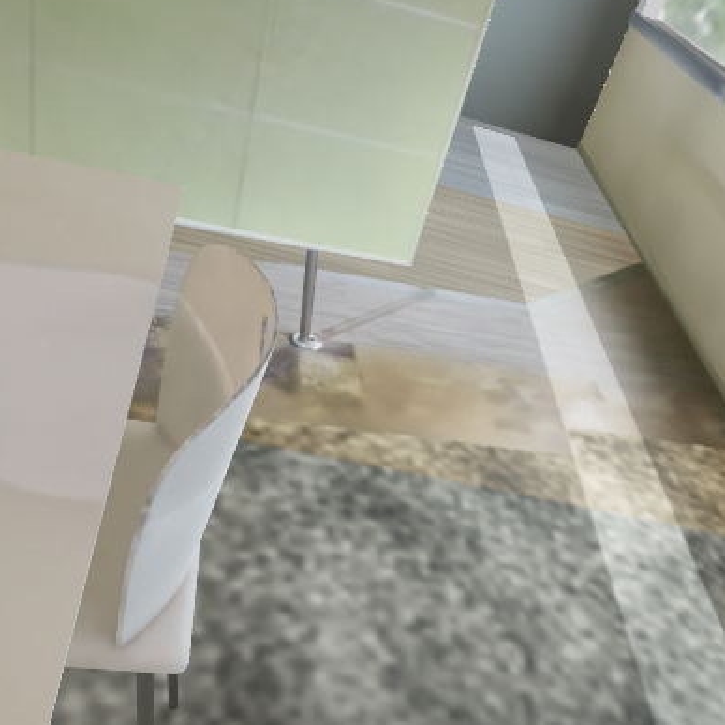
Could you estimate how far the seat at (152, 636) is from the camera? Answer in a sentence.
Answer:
Its depth is about 90 centimetres.
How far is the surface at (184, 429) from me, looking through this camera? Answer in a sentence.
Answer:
That's 112 centimetres.
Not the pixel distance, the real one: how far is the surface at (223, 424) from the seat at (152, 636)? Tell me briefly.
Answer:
Looks like 31 centimetres.
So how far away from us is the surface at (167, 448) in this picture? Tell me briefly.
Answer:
About 115 centimetres.
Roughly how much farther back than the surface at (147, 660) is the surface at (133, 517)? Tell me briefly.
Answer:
15 centimetres behind.
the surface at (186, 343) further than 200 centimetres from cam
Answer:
No.
